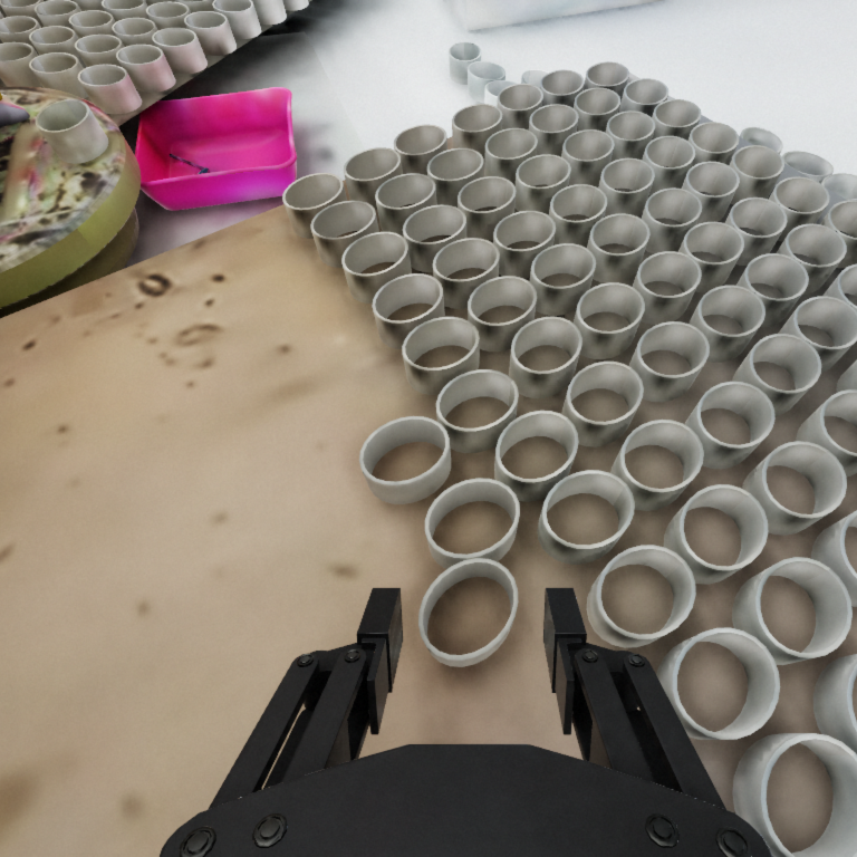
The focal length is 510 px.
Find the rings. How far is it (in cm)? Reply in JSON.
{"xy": [567, 108], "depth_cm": 31.7}
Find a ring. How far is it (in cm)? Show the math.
Pixel: (414, 288)
Edge pixels: (377, 328), (439, 282)
Span in the image = √((439 − 377)² + (328 − 282)²) = 77 px
True span ≈ 3.6 cm
Distance = focal length × true span / span in the image = 510 × 3.6 / 77 = 23.8 cm
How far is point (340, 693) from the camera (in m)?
0.11
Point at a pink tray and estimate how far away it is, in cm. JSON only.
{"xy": [240, 134], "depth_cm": 39.3}
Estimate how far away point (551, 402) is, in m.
0.22
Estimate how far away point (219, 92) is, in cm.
42.9
